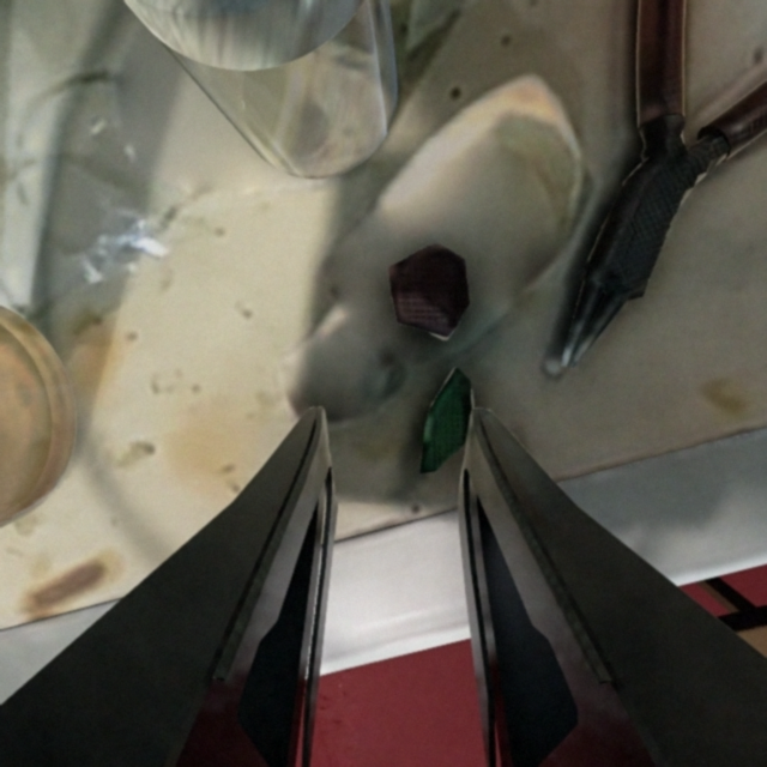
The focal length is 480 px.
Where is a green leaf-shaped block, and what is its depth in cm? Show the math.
Pixel: (458, 386)
Edges: (437, 469), (459, 369)
Span in the image = √((459 - 437)² + (469 - 369)²) = 102 px
True span ≈ 2.5 cm
Distance = focal length × true span / span in the image = 480 × 2.5 / 102 = 11.8 cm
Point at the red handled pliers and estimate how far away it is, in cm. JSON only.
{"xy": [645, 230], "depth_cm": 10.7}
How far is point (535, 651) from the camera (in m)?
0.08
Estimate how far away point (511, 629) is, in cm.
8.2
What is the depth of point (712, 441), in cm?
11.6
